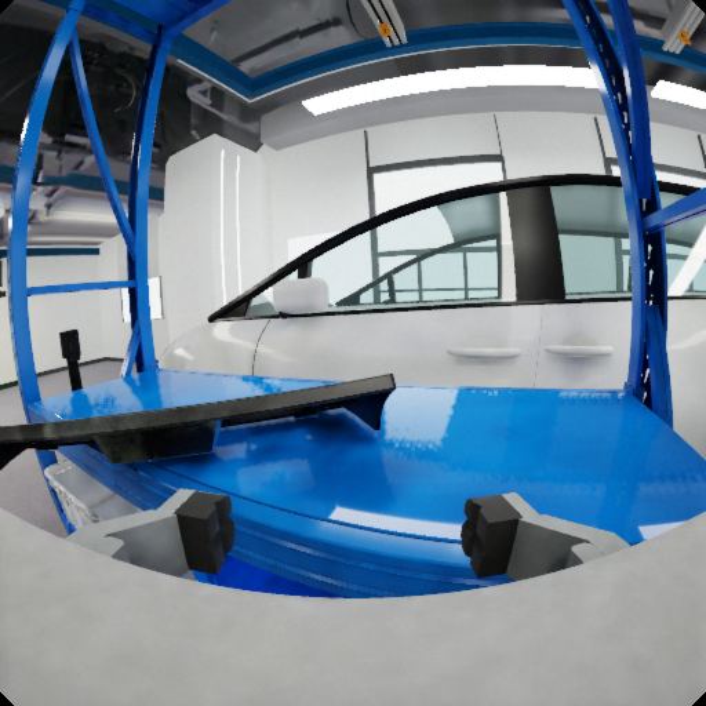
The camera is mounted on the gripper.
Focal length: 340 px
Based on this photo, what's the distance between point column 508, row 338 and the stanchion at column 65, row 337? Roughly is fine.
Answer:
approx. 1.31 m
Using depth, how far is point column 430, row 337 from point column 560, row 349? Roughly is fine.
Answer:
approx. 0.40 m
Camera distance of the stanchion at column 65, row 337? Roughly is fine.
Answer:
approx. 0.72 m
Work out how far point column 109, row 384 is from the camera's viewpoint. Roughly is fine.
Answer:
approx. 0.68 m
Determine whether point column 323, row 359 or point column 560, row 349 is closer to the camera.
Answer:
point column 560, row 349
